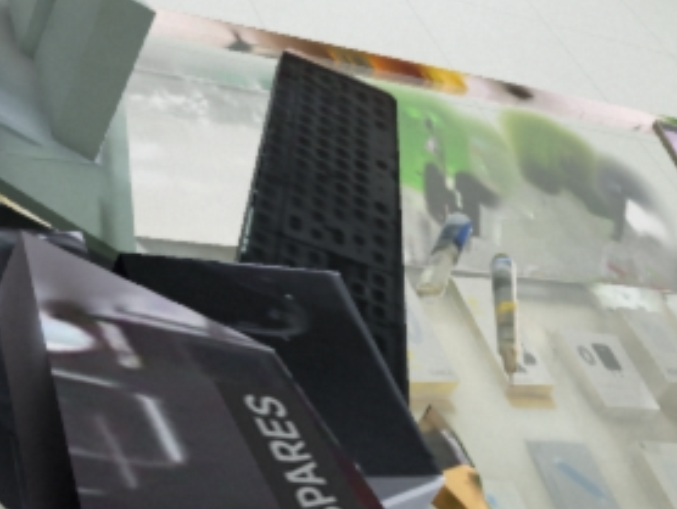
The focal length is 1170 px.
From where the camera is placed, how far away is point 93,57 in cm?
78.9

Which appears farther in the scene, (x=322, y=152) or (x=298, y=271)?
(x=322, y=152)

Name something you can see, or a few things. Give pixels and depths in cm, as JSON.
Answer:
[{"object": "standing carton", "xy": [105, 15], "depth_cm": 77.2}]

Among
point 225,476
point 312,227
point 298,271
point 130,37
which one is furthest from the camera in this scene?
point 312,227

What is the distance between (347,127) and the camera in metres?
1.023

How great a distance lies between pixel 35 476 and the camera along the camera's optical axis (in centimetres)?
42.1

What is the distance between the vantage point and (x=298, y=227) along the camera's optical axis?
0.879 m

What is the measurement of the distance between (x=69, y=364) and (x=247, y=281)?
0.569 feet

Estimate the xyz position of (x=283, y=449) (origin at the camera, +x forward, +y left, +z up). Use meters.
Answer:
(0.441, 0.020, -0.072)

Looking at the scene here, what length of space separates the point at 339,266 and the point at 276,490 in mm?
449

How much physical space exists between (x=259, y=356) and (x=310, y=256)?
15.31 inches

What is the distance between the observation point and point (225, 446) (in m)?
0.429

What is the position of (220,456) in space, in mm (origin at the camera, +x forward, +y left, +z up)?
(425, 42, -72)

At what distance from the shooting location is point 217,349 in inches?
18.29

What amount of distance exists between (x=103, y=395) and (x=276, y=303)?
174 millimetres

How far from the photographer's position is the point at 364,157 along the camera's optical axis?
99.9 cm

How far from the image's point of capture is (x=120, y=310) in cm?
45.6

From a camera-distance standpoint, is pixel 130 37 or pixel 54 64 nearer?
pixel 130 37
